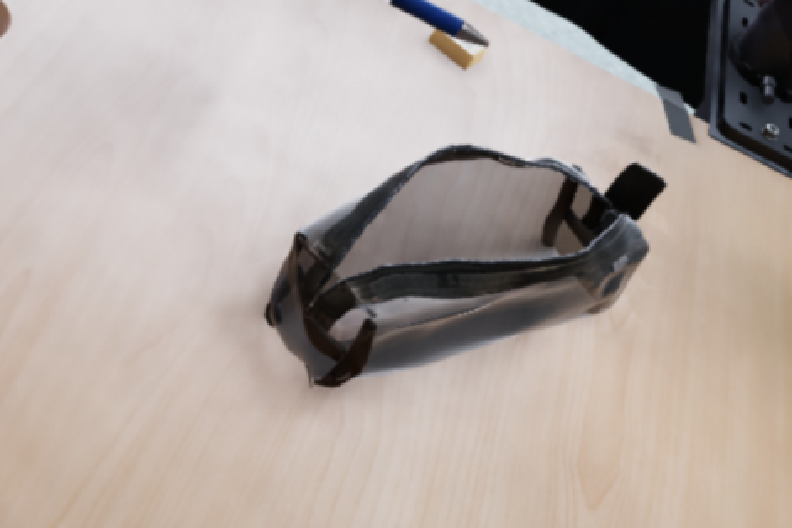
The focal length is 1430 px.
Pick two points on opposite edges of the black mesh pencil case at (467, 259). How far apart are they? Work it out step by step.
Real size ≈ 9.9 cm
Edges: (435, 151), (493, 344)
Size in the image = √((493 - 435)² + (344 - 151)²) = 202 px
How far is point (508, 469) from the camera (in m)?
0.674
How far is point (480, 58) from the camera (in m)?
0.914
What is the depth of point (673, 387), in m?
0.772
